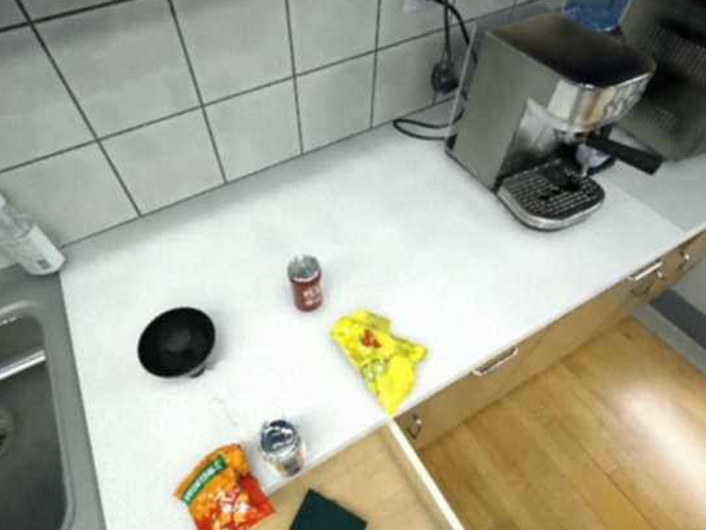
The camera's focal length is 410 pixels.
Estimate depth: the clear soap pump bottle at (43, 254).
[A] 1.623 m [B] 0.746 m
[B]
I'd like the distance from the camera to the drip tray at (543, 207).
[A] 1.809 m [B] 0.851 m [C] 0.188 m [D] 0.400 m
[B]
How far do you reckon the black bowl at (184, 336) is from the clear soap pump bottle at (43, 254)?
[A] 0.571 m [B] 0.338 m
[B]
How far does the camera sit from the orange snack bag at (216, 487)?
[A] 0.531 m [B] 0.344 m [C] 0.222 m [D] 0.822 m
[A]
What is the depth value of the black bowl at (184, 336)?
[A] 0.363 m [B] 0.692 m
[B]
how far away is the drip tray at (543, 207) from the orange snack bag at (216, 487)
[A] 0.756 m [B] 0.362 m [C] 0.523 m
[A]
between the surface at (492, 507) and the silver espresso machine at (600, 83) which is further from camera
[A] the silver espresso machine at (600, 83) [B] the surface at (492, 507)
[B]
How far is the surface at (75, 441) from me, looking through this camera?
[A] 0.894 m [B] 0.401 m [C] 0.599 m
[C]
